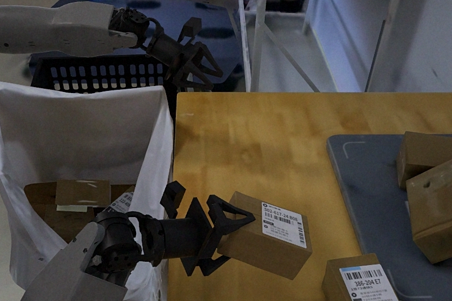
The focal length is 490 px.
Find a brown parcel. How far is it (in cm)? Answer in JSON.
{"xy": [283, 231], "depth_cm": 76.5}
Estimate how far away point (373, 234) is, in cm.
98.7
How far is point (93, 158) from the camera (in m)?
1.364
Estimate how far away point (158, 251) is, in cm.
66.4
